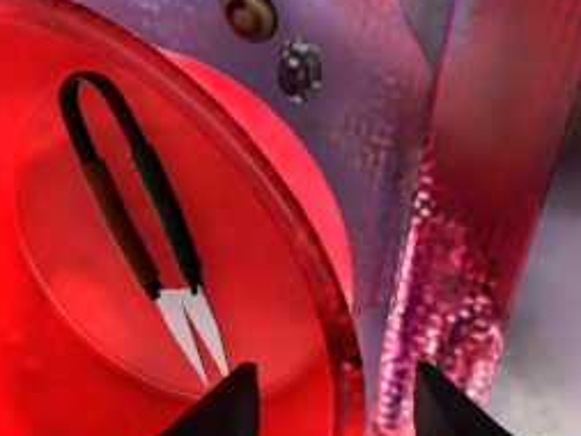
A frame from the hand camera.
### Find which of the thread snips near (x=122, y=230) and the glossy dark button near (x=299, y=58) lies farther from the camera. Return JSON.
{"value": "thread snips"}

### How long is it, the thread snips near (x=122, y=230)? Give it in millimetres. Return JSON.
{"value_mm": 80}

